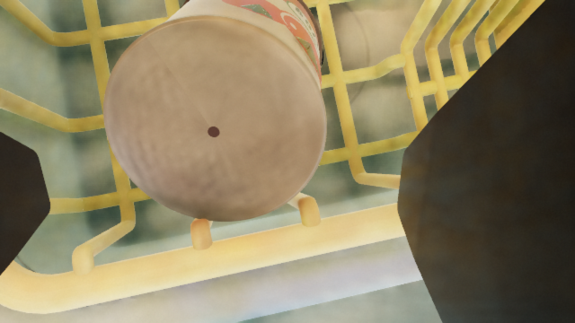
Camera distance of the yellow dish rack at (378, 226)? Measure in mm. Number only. 114
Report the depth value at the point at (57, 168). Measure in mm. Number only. 149
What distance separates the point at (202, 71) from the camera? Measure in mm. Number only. 98
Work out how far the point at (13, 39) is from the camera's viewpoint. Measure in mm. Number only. 138
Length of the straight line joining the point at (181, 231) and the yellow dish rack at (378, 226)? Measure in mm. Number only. 76
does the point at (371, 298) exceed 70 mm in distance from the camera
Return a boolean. true
